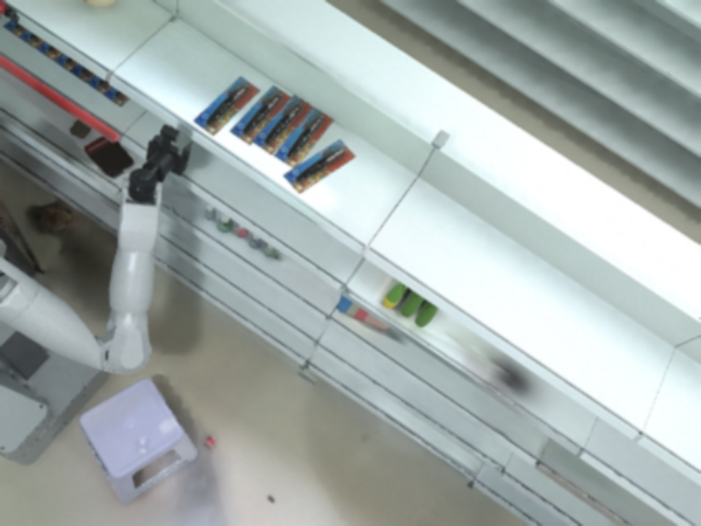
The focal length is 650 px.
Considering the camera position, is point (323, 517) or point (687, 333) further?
point (323, 517)

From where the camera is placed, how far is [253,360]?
2.980 metres

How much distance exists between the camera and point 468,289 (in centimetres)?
181.2

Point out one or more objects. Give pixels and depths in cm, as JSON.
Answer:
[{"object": "dark packet", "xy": [97, 149], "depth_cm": 239.6}]

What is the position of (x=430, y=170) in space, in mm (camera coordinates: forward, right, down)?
(1886, 233, -269)

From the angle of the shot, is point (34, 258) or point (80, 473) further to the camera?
point (34, 258)

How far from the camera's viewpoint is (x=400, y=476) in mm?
2905

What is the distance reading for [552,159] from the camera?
6.777 feet

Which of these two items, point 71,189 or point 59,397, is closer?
point 59,397

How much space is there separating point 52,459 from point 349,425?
1.254 meters

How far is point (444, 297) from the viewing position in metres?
1.790

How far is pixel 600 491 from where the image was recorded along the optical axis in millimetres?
2280

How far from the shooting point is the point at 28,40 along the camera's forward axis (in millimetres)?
2197

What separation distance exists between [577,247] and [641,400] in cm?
45.7

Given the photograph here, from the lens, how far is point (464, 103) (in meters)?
2.086

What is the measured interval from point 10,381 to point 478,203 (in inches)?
70.76

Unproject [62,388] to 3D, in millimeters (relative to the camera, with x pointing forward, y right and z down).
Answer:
(2525, -1125, 489)

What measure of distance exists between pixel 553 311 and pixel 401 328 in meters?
0.472
